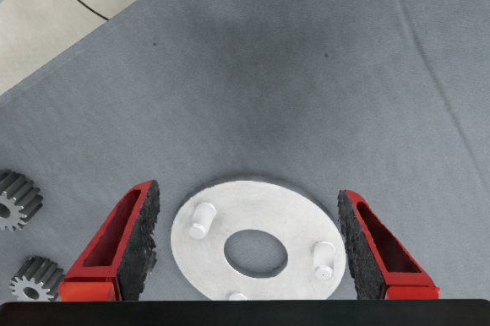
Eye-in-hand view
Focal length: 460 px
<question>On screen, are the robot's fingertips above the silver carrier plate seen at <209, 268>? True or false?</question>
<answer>true</answer>
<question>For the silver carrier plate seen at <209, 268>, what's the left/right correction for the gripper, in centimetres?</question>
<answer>left: 2.8 centimeters</answer>
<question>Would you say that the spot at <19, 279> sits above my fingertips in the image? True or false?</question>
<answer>false</answer>
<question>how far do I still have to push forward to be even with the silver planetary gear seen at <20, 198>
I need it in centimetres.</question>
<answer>~14.9 centimeters</answer>
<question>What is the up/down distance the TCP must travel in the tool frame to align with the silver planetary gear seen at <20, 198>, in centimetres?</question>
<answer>down: 10.5 centimeters</answer>
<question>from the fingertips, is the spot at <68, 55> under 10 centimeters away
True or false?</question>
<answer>false</answer>
